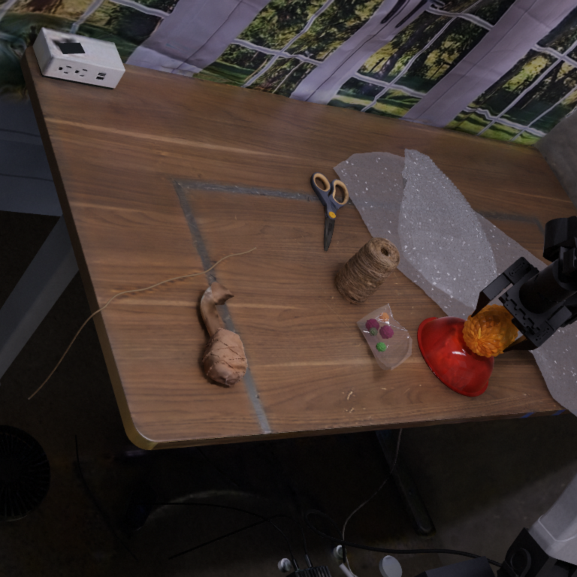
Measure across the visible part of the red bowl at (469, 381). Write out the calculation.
Real size ≈ 16.4 cm
Opposite edges: (428, 318), (483, 392)
Size in the image = √((483 − 428)² + (392 − 318)²) = 92 px
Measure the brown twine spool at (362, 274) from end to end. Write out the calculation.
Real size ≈ 12.4 cm
Opposite edges: (342, 295), (393, 244)
Size in the image = √((393 − 342)² + (295 − 244)²) = 72 px
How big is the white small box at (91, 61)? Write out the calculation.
Real size ≈ 15.3 cm
Opposite edges: (33, 50), (124, 68)
Size in the image = √((124 − 33)² + (68 − 50)²) = 93 px
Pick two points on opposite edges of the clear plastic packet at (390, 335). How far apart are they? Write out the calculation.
Real size ≈ 6.4 cm
Opposite edges: (370, 348), (403, 327)
Size in the image = √((403 − 370)² + (348 − 327)²) = 39 px
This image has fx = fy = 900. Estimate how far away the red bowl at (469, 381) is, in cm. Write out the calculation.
Depth = focal length × real size / size in the image = 900 × 16.4 / 92 = 160.4 cm
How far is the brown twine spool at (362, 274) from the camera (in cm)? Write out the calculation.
Depth = focal length × real size / size in the image = 900 × 12.4 / 72 = 155.0 cm
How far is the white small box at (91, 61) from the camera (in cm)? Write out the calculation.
Depth = focal length × real size / size in the image = 900 × 15.3 / 93 = 148.1 cm
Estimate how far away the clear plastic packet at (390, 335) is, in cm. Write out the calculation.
Depth = focal length × real size / size in the image = 900 × 6.4 / 39 = 147.7 cm
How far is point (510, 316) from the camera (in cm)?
153.5
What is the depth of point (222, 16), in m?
1.57
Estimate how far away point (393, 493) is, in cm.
261.1
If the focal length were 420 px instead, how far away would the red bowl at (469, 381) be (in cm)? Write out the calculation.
Depth = focal length × real size / size in the image = 420 × 16.4 / 92 = 74.9 cm
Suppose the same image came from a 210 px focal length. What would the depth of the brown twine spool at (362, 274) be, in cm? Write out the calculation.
Depth = focal length × real size / size in the image = 210 × 12.4 / 72 = 36.2 cm
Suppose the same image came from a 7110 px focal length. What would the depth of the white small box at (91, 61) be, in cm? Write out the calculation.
Depth = focal length × real size / size in the image = 7110 × 15.3 / 93 = 1169.7 cm
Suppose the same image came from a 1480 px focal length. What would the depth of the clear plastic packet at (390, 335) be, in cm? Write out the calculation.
Depth = focal length × real size / size in the image = 1480 × 6.4 / 39 = 242.9 cm
